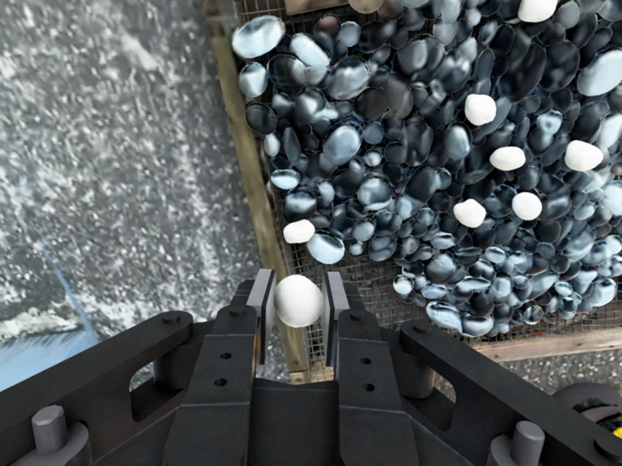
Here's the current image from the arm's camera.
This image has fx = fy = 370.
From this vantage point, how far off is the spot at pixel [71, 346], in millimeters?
405 millimeters.
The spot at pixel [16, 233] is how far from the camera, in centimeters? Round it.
38 centimeters.
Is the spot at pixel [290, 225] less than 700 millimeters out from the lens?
Yes.
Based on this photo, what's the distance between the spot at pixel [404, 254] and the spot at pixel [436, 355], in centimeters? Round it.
24 centimeters.
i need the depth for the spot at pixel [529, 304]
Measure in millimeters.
414 millimeters.
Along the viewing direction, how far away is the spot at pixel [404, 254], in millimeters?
334 millimeters.
